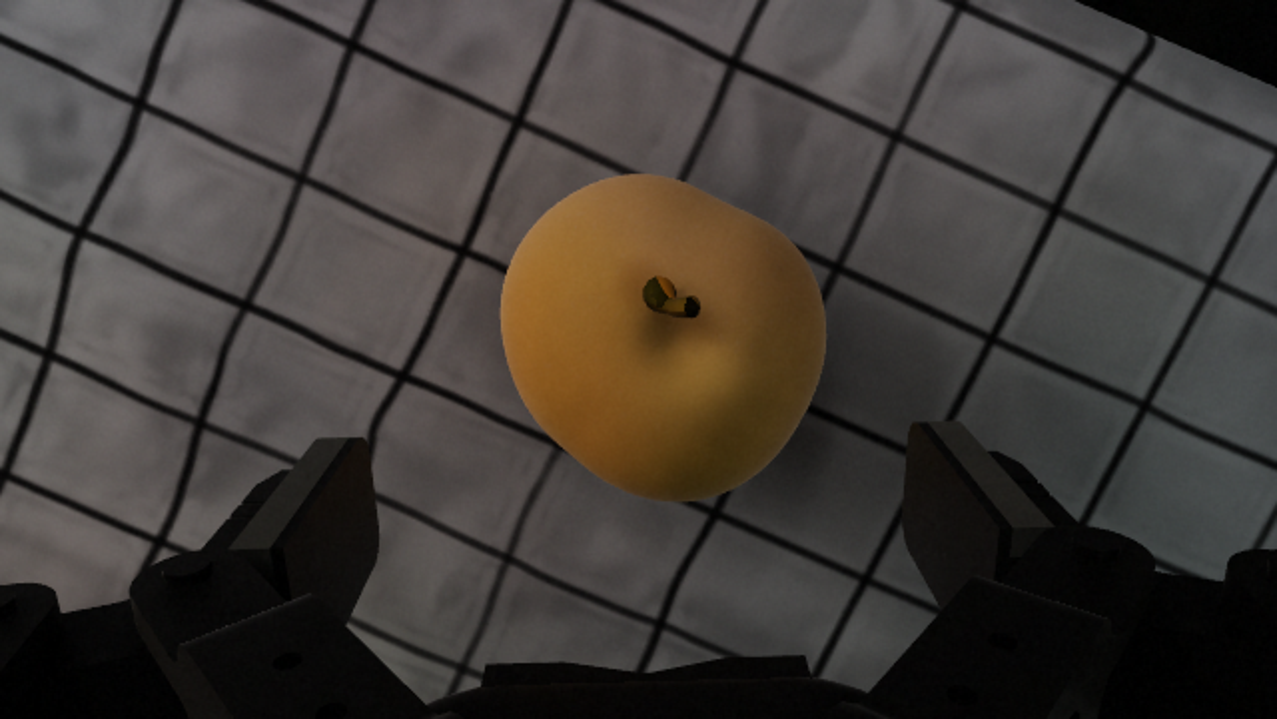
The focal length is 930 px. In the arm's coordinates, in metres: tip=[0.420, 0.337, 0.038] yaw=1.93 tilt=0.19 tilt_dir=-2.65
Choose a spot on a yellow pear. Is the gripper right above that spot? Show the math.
Yellow pear: at (619, 310)
Where the gripper would land: (642, 425)
Error right in the image ≈ -0.004 m
Error up in the image ≈ 0.023 m
Image right, in the arm's axes = (cos(yaw), sin(yaw)) = (cos(1.93), sin(1.93)) = (-0.352, 0.936)
Image up, in the arm's axes = (-sin(yaw), cos(yaw)) = (-0.936, -0.352)
Move = error right × image right + error up × image up = -0.004 × (-0.352, 0.936) + 0.023 × (-0.936, -0.352) = (-0.020, -0.012) m
Target = tip + move = (0.420, 0.337) + (-0.020, -0.012) = (0.400, 0.325) m
Distance to move = √((-0.020)² + (-0.012)²) = 0.023 m
Lined up (within 0.02 m)? 0.023 ≥ 0.02, so no
